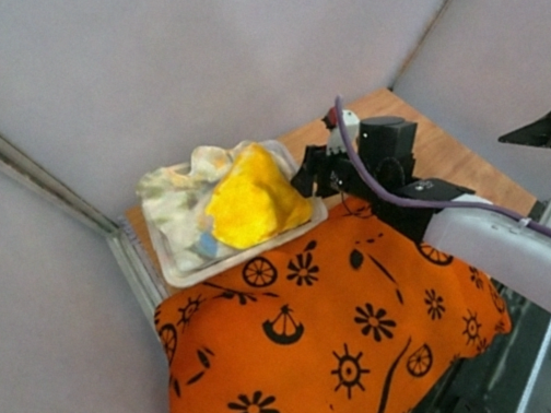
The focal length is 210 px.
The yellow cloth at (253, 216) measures 18.7 cm across.
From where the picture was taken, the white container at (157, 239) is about 39.2 cm away.
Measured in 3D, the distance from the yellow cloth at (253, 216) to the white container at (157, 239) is 17.8 cm.
